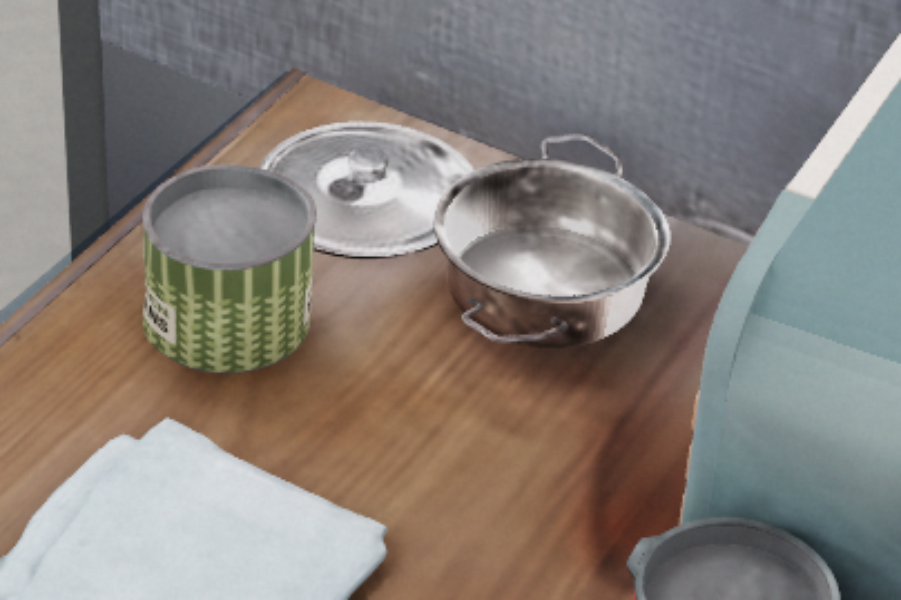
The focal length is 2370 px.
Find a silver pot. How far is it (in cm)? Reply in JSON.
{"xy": [540, 235], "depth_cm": 98.2}
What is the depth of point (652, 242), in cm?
94.5
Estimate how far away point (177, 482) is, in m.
0.838
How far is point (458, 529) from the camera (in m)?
0.839
